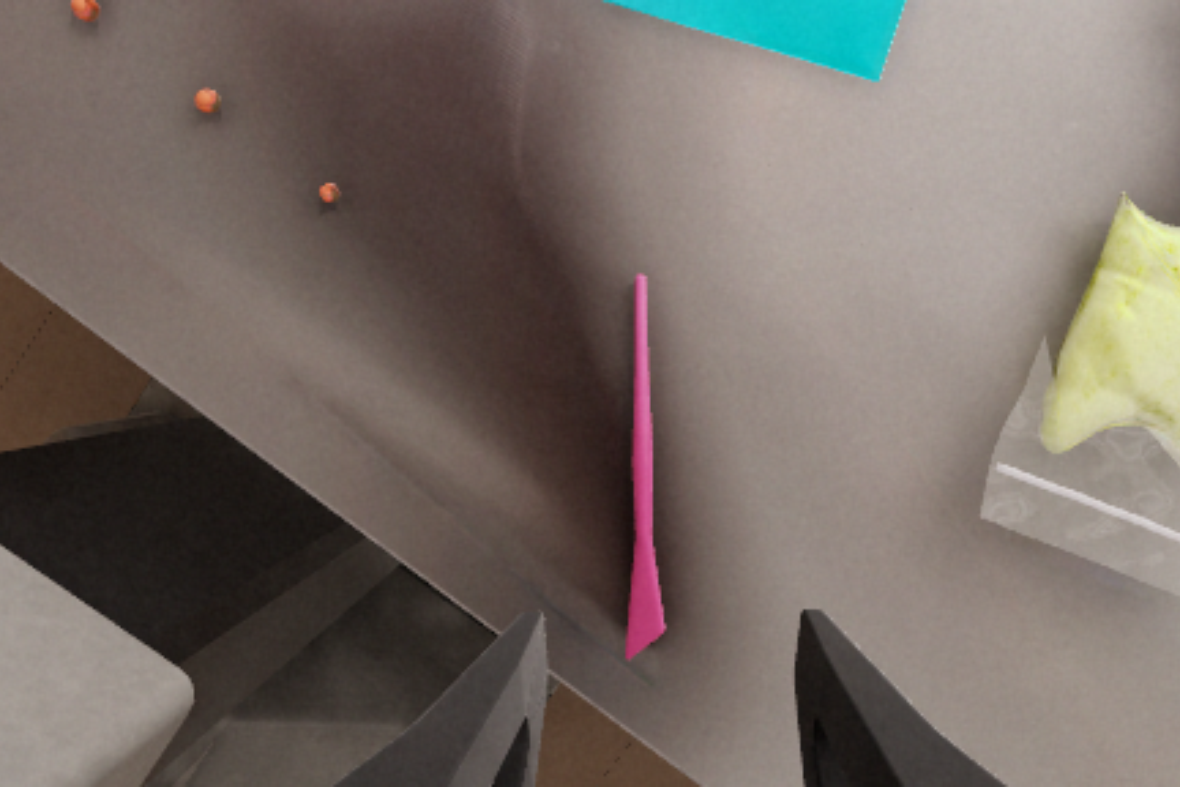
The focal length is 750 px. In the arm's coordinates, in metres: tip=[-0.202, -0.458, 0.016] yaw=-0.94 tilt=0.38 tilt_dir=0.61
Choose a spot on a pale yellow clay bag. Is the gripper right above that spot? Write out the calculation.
Pale yellow clay bag: pixel (1080, 435)
Spot straight below the gripper: (666, 505)
Offset right in the picture ≈ 0.100 m
Offset up in the picture ≈ 0.023 m
Picture right, in the arm's axes = (cos(yaw), sin(yaw)) = (cos(-0.94), sin(-0.94)) = (0.590, -0.808)
Picture up, in the arm's axes = (-sin(yaw), cos(yaw)) = (0.808, 0.590)
Move = offset right × picture right + offset up × picture up = 0.100 × (0.590, -0.808) + 0.023 × (0.808, 0.590) = (0.078, -0.067) m
Goal = tip + move = (-0.202, -0.458) + (0.078, -0.067) = (-0.124, -0.525) m
Distance to move = √(0.078² + (-0.067)²) = 0.103 m
Lined up (within 0.02 m)? 0.103 ≥ 0.02, so no
